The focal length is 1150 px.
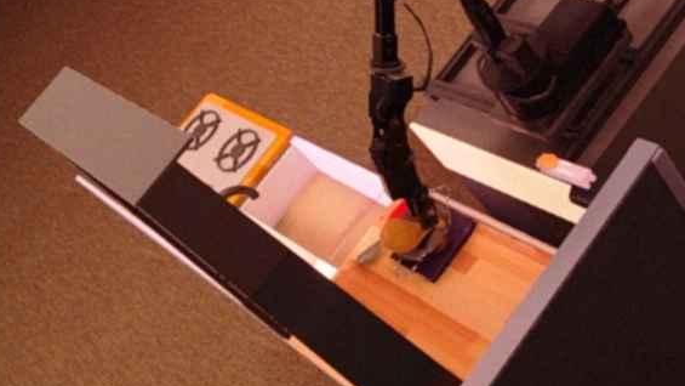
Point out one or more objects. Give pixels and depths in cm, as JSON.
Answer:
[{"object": "round silver container", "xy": [437, 244], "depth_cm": 155.7}, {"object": "toy chicken drumstick", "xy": [394, 237], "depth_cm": 158.1}]

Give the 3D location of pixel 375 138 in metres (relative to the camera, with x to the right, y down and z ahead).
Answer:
(0.043, -0.071, 1.522)

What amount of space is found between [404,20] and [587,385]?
1.779m

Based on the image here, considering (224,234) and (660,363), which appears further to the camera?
(660,363)

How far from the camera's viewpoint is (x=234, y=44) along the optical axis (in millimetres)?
3420

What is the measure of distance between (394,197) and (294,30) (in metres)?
1.791

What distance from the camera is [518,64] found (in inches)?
59.94

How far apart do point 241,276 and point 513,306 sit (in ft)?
1.391

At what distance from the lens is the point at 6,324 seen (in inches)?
127.70

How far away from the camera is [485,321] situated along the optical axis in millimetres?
1481

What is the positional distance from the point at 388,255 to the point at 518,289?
24.5 cm

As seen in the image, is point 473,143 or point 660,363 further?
point 473,143

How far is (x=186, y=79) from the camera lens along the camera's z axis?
3.469 m

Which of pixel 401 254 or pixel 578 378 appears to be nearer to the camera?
pixel 578 378

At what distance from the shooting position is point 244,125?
2.088m

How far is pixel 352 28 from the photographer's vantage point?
3090 millimetres

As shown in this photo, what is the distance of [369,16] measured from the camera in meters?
3.076

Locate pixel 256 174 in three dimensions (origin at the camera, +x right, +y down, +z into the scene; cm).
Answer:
(-14.8, -3.2, 198.3)
